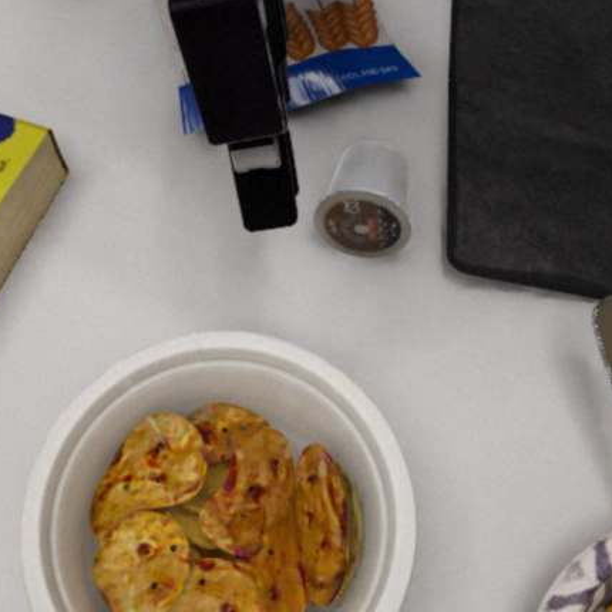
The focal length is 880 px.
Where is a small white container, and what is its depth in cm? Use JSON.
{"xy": [369, 194], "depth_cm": 42.8}
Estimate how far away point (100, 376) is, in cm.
37.4
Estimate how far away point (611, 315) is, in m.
0.380
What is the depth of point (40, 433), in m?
0.426
